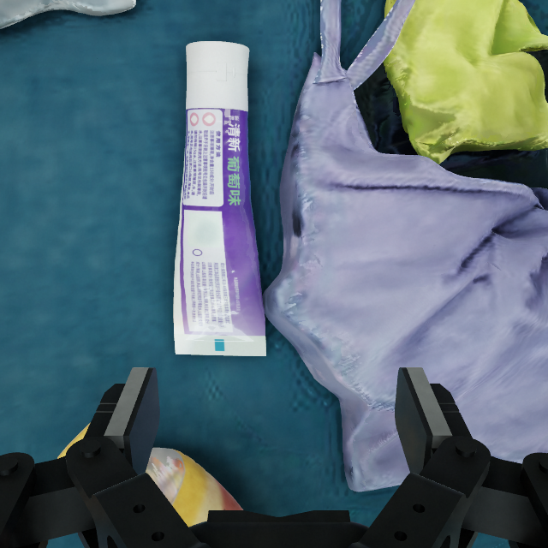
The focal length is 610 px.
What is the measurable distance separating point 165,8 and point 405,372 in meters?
0.241

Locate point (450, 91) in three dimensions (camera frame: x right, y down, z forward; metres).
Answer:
(0.087, -0.090, 0.301)

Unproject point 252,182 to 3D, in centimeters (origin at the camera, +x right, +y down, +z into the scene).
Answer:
(-1.2, -5.0, 33.5)

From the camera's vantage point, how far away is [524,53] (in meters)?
0.299

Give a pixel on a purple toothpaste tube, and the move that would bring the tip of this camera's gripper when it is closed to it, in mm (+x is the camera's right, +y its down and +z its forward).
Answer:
(221, 314), offset (-30, -15, 131)

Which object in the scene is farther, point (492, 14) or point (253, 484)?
point (253, 484)

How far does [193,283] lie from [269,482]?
127mm

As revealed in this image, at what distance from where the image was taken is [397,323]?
0.270 meters

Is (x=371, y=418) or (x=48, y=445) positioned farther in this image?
(x=48, y=445)

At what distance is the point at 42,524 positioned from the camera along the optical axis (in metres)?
0.146

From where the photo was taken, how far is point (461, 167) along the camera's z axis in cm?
31.3

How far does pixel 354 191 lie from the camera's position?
286 millimetres

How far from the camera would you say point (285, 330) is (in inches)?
12.99

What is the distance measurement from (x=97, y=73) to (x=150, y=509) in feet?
0.871

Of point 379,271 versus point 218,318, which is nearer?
point 379,271

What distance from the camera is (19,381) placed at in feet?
1.137

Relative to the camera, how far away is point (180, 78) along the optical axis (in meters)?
0.328

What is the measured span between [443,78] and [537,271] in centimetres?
11.1
